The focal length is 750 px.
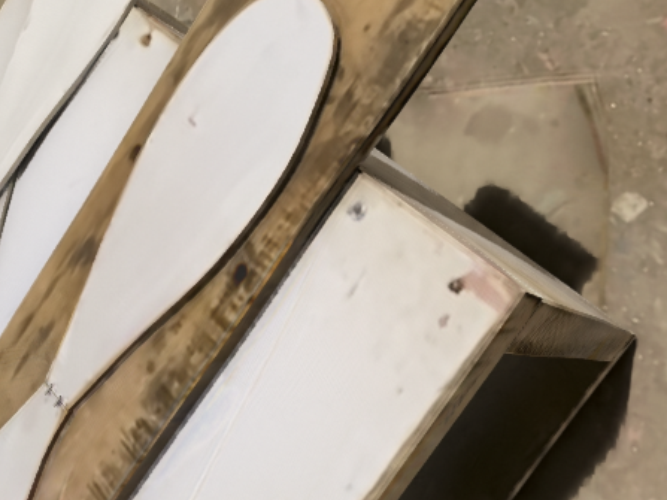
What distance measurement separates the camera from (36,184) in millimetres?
370

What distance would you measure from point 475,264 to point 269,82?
105mm

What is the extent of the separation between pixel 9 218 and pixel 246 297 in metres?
0.16

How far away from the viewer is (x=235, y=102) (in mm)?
293

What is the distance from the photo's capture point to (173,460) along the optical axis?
309 millimetres

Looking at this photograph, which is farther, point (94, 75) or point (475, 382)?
point (94, 75)

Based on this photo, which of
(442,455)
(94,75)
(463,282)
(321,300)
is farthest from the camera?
(442,455)

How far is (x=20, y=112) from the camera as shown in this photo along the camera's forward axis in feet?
1.22

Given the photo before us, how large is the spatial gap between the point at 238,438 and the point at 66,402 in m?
0.08

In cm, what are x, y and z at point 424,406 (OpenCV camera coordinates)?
(3.2, 5.4, 25.9)

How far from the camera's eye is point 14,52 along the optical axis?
1.247 ft

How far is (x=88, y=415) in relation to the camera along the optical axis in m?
0.32

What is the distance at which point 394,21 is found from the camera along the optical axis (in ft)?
0.88

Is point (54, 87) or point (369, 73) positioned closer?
point (369, 73)

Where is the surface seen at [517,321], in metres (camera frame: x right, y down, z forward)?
(0.064, 0.025, 0.260)

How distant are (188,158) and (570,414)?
1.113 feet

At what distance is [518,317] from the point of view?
10.15 inches
